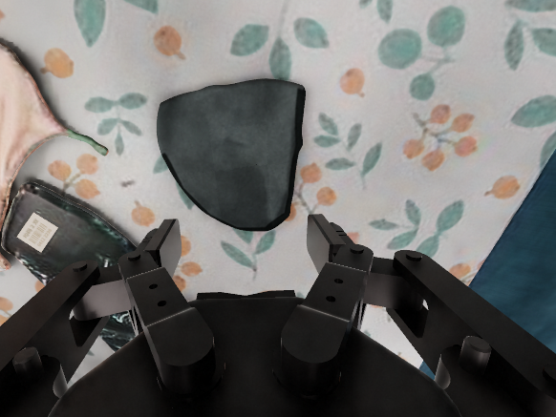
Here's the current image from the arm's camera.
The fingertips would come level with pixel x=508, y=178 after a forward move of 129 millimeters.
From the lens, pixel x=203, y=286 is about 319 millimeters away.
To bring the tool in line with pixel x=508, y=178, nudge it right.
